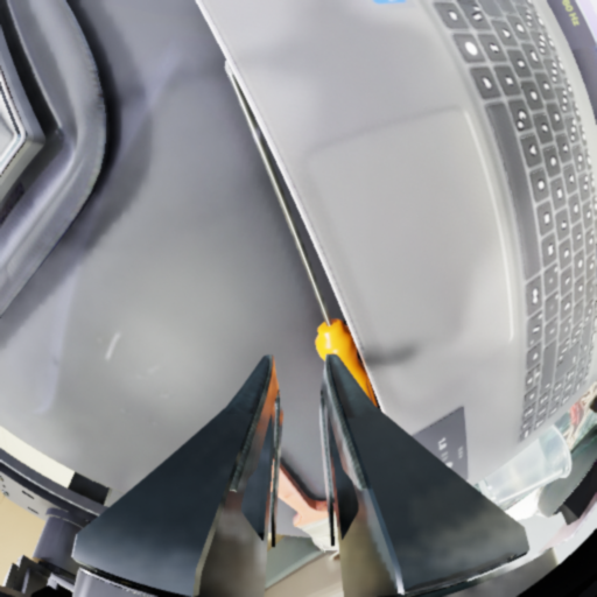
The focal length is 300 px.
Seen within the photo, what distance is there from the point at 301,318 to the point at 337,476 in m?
0.08

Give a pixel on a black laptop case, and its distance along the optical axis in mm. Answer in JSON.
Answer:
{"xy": [71, 177], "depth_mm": 93}

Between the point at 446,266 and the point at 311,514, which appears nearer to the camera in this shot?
the point at 446,266

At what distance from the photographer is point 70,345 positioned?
0.425 ft

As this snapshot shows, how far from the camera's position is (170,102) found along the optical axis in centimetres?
10.1

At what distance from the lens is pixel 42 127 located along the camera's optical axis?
85 millimetres

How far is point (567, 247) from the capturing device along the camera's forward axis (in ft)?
0.41

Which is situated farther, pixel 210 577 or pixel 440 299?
pixel 440 299

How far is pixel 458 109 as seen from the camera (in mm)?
95

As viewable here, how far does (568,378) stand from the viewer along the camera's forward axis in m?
0.17

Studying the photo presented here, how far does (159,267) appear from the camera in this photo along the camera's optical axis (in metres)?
0.12

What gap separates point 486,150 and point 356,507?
0.486ft

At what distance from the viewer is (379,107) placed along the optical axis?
0.304 ft

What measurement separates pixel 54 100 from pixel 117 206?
0.07 metres

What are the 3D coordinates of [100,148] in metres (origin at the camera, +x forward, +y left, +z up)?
(0.093, 0.082, 0.063)

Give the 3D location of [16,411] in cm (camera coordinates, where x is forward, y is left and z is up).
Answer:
(13.8, 21.1, -8.4)

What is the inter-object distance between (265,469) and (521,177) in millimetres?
167

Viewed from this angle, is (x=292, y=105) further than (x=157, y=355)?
No
